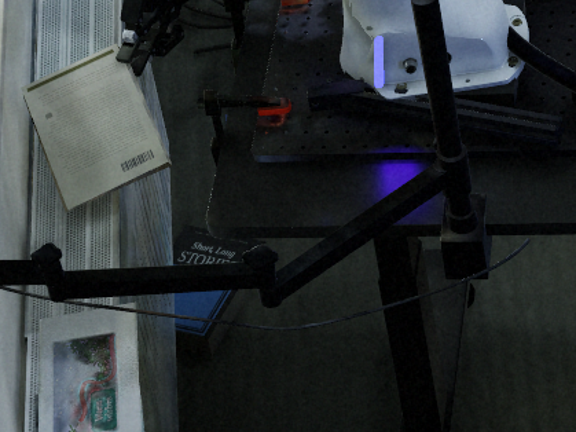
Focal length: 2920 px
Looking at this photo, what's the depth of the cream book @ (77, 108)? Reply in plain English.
The picture puts the cream book @ (77, 108) at a depth of 12.3ft.
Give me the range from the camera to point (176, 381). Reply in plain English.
Point (176, 381) has a depth from the camera of 13.3ft.
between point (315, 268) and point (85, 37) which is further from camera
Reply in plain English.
Comparing point (315, 268) with point (85, 37), the object at greater depth is point (85, 37).
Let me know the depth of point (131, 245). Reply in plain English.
The range from the camera to point (131, 245) is 12.4ft.
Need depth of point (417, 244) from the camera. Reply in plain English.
Along the camera's viewing axis, point (417, 244) is 12.4ft out.
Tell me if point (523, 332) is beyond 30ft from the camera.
No.
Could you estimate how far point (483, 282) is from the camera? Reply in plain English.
The distance from the camera to point (483, 282) is 14.0ft.
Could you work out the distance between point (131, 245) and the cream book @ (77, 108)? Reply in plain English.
The distance separating point (131, 245) and the cream book @ (77, 108) is roughly 0.6ft.
